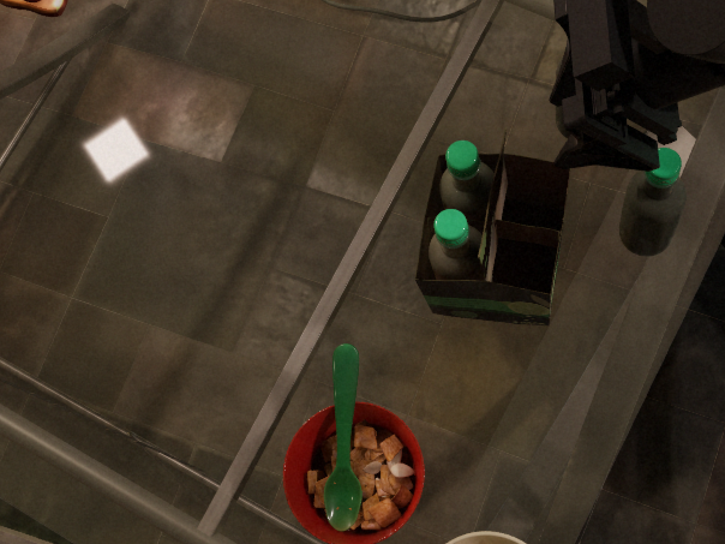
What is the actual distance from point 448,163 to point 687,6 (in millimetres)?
281

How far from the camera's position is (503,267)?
0.960 metres

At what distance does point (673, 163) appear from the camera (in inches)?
31.02

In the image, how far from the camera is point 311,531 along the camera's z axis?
0.877 metres

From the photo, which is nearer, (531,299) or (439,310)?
(531,299)

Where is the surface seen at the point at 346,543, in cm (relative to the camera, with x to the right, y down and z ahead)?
(-1.3, 22.1, 87.5)

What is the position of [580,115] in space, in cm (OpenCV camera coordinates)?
(13.4, -9.6, 65.0)

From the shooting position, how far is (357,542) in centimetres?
88.0

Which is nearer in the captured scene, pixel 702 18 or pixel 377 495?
pixel 702 18

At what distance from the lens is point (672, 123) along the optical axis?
0.695 m

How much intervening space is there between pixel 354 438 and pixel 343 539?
8.5 cm

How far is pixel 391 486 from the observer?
2.968 feet

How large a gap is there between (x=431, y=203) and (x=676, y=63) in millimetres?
287

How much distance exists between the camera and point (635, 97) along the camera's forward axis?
66.4 cm

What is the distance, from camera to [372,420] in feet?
3.043

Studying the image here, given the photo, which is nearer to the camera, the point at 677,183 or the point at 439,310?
the point at 677,183

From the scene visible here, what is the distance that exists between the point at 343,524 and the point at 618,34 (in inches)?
19.30
